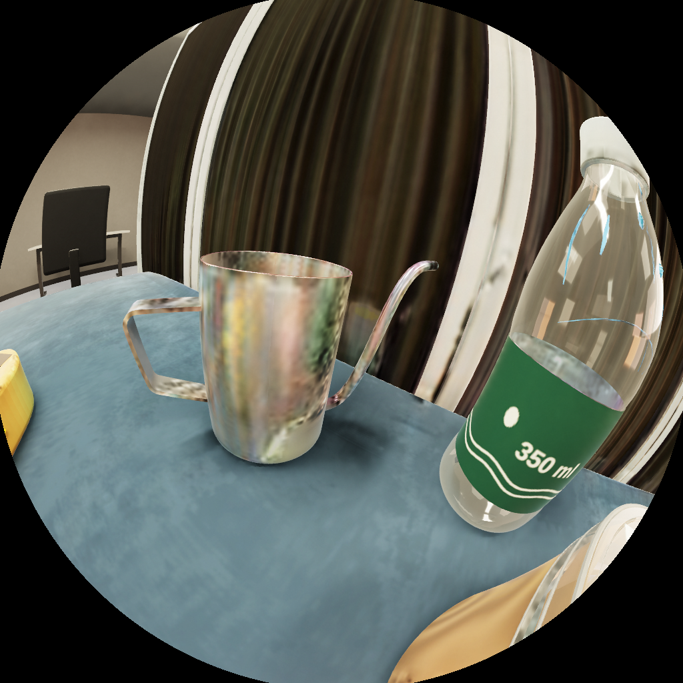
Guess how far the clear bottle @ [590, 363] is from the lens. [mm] 39 millimetres.
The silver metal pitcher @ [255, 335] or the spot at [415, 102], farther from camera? The spot at [415, 102].
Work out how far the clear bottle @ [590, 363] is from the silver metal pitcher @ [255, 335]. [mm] 93 millimetres.
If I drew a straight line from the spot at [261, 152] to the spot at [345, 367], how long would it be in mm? 339 millimetres.
